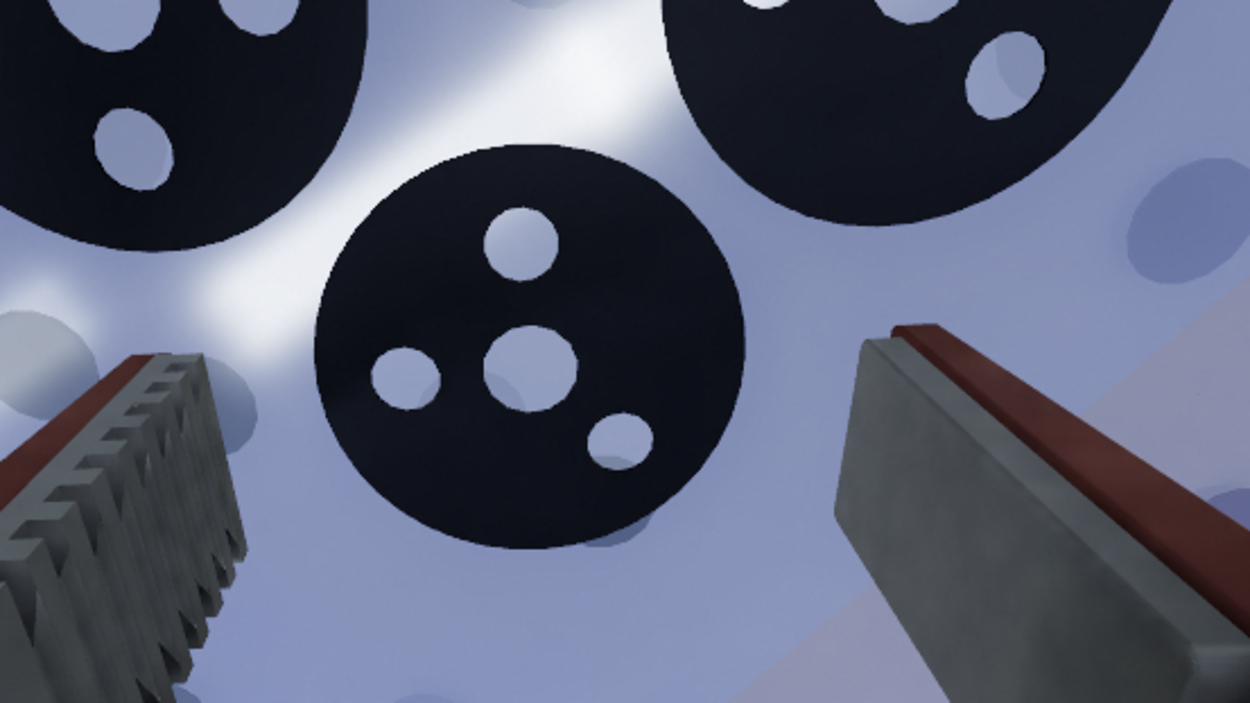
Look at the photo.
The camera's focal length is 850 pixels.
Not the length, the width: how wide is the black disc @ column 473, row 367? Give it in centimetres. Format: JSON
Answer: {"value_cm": 4.6}
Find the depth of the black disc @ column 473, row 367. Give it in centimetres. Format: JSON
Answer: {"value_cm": 9.2}
